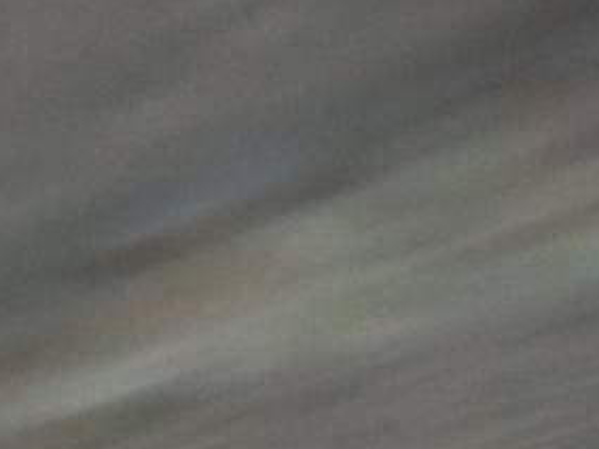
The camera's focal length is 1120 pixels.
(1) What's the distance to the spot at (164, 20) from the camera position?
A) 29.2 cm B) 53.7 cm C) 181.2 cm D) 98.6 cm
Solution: A)
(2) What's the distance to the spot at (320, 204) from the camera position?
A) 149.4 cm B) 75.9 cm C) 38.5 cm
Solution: C)
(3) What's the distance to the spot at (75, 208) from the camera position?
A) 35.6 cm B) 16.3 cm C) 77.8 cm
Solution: A)
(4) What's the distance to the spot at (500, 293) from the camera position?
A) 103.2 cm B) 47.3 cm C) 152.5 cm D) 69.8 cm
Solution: B)
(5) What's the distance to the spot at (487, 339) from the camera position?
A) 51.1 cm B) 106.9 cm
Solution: A)
